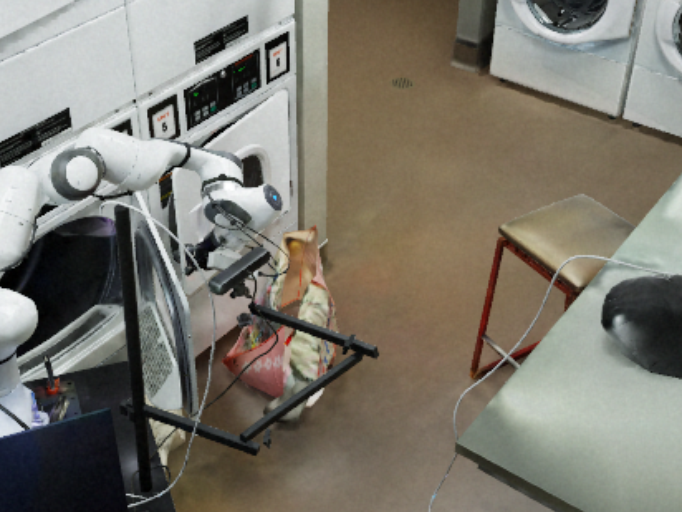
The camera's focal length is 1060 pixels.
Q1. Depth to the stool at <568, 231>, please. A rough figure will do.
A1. 3.2m

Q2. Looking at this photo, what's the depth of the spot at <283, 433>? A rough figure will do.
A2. 3.4m

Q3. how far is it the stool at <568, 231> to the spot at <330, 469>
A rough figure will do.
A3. 1.0m

